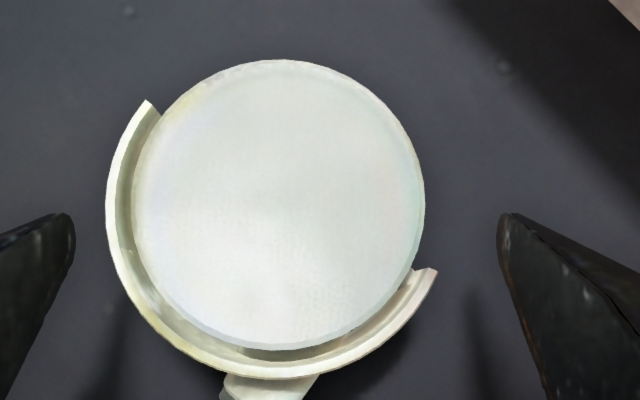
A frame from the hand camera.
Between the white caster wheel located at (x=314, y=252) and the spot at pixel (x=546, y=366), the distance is 0.033 m.
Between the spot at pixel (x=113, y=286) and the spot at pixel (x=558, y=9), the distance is 0.109 m.
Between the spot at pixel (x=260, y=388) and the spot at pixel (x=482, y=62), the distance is 0.080 m.
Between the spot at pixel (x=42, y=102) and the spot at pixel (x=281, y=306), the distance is 0.077 m.
